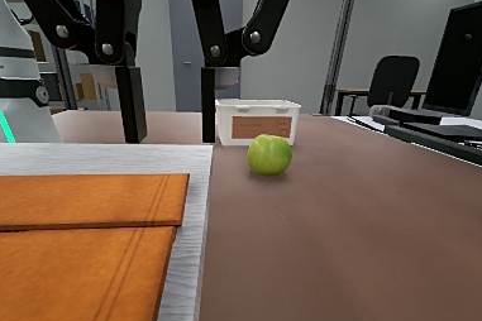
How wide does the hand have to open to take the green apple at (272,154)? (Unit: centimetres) 8.1 cm
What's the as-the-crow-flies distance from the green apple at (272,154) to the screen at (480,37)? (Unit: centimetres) 90.4 cm
